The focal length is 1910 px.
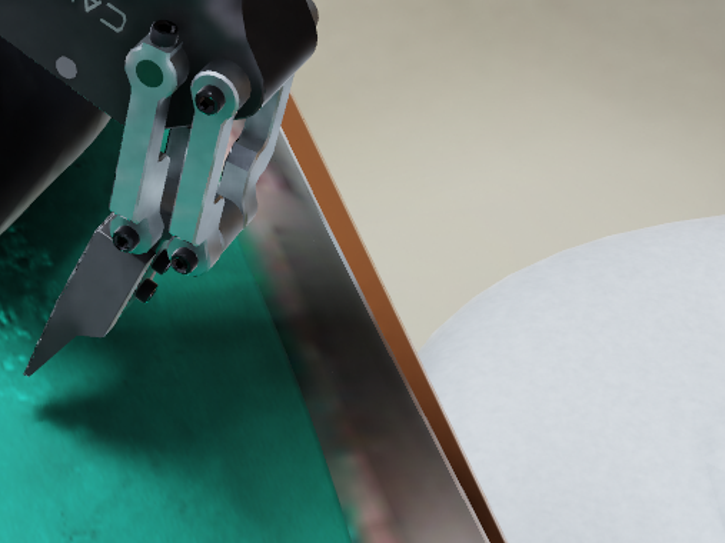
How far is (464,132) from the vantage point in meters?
1.379

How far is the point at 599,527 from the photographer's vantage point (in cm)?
80.7

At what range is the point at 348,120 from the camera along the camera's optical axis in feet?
4.472

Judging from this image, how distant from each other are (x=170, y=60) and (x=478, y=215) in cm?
97.4

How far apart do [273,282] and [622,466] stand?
0.364 metres

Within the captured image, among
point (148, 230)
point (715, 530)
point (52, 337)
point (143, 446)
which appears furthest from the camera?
point (715, 530)

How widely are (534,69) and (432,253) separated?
23.2 centimetres

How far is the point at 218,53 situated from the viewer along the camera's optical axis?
1.158 feet

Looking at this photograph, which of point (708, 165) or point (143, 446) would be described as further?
point (708, 165)

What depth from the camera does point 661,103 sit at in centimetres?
144.8

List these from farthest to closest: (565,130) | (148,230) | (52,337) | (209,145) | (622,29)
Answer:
(622,29) → (565,130) → (52,337) → (148,230) → (209,145)

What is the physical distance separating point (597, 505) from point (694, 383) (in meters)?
0.093

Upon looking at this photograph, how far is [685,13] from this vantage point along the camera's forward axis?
1.538 m

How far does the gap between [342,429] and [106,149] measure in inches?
4.40

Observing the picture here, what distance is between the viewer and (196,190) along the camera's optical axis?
0.365 meters

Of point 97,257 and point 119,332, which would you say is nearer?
point 97,257

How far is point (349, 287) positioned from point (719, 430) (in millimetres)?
379

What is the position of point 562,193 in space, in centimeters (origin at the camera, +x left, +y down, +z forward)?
(-14.2, -5.5, 135.2)

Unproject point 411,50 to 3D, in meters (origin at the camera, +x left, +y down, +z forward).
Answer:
(-0.037, -0.166, 1.434)

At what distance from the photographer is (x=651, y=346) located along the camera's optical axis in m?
0.890

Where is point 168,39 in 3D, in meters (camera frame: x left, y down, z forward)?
(0.036, -0.043, 0.350)

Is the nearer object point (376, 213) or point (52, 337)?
point (52, 337)

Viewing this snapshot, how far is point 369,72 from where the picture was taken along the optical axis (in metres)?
1.407
